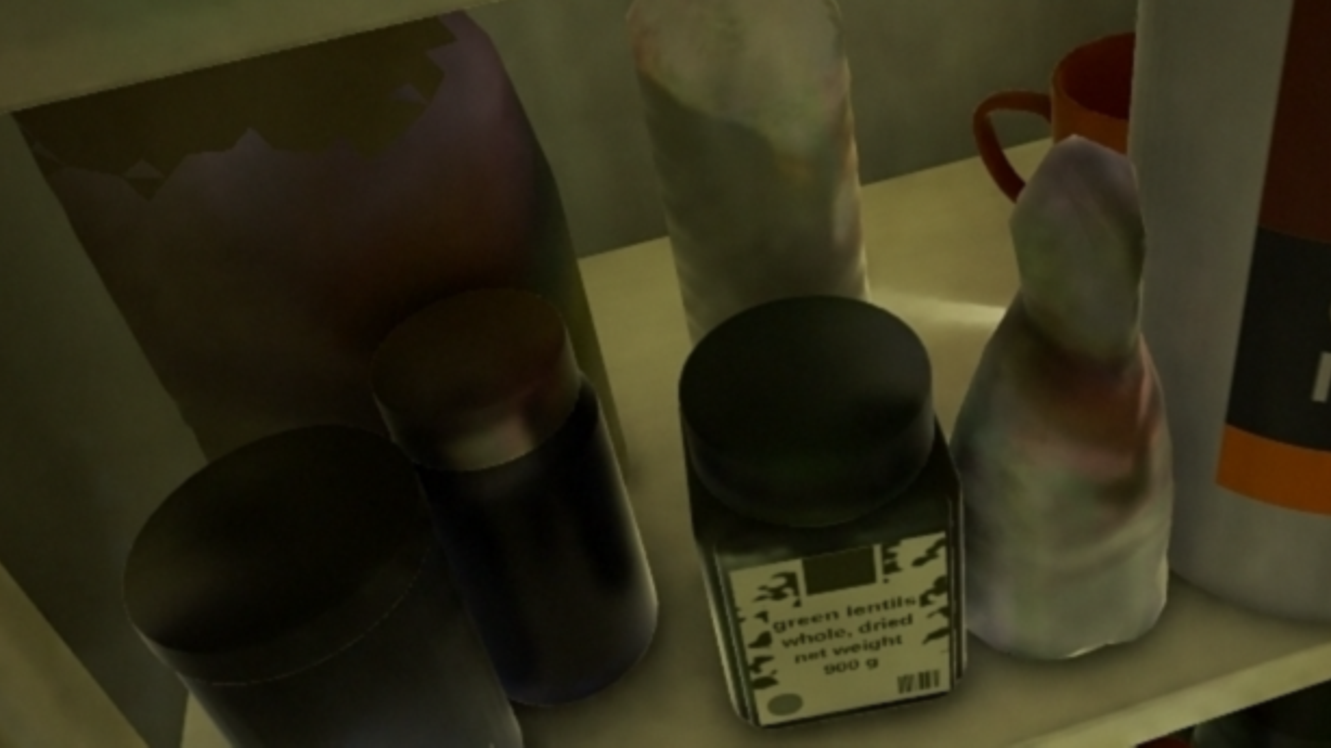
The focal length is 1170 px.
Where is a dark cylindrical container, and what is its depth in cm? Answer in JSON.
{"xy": [378, 636], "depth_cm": 28.7}
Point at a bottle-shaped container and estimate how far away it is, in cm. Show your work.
Location: (1061, 456)
Edges: (960, 405), (1161, 388)
Span in pixels = √((1161 - 960)² + (405 - 388)²) = 202 px
Physical span ≈ 5.8 cm
Depth = focal length × physical span / span in pixels = 1170 × 5.8 / 202 = 33.6 cm
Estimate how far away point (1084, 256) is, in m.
0.29
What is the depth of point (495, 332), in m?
0.34
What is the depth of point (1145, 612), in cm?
37.2
